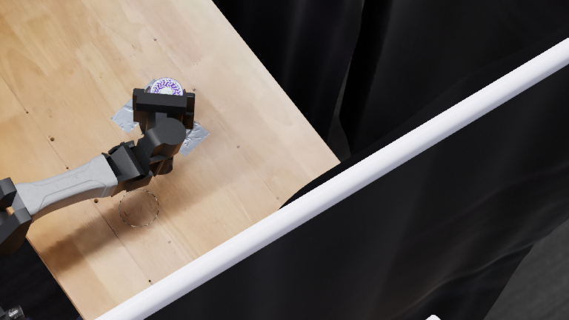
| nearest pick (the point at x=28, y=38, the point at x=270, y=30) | The point at x=28, y=38 |
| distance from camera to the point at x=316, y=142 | 9.8 ft |
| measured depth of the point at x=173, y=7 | 10.1 ft |
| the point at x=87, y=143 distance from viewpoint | 9.7 ft |
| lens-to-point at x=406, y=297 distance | 8.7 ft |
